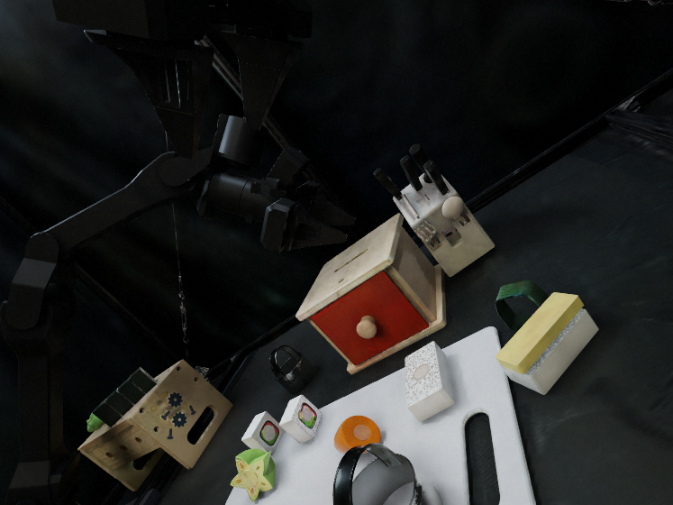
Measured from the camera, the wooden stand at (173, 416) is 25.0 in away.
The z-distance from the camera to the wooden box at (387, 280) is 16.7 in.
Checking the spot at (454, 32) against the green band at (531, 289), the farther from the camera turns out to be the spot at (454, 32).
